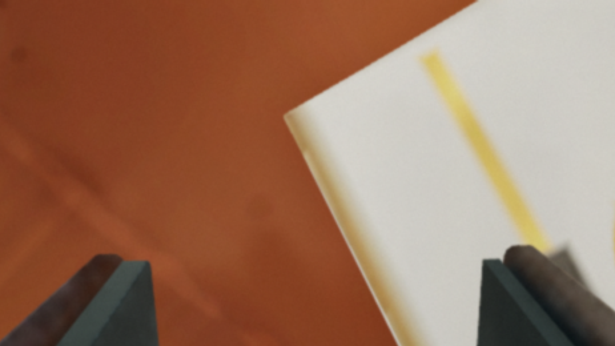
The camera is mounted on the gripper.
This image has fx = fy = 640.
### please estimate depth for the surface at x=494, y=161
10.9 cm

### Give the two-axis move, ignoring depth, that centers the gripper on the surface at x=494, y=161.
3.1 cm right, 1.5 cm up

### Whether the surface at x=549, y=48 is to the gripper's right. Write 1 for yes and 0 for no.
1

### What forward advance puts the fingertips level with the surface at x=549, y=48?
4.1 cm

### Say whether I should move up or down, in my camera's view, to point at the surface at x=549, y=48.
up

